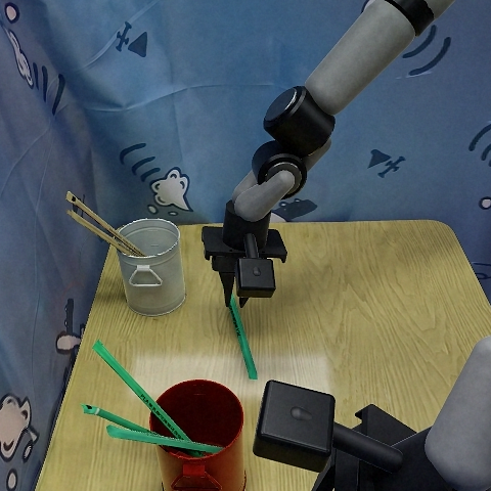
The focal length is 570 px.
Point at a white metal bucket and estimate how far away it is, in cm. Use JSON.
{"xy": [158, 295], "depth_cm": 84.6}
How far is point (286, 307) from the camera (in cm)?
86.6
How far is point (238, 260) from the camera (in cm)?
64.8
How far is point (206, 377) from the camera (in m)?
0.770
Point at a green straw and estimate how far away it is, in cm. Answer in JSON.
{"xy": [233, 307], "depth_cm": 86.7}
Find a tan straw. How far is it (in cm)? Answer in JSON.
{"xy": [117, 234], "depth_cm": 83.7}
